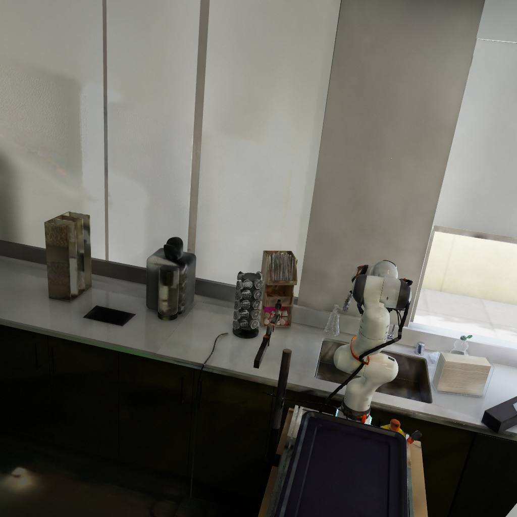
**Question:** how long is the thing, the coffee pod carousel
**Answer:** Around 36 centimeters, longest side.

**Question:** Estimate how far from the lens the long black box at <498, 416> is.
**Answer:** Estimated at 223 centimeters.

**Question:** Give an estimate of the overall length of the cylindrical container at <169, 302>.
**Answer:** I make the cylindrical container at <169, 302> about 28 centimeters.

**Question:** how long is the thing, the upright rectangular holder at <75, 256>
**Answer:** It comes to about 53 centimeters.

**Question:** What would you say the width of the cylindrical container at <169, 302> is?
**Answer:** Close to 11 centimeters.

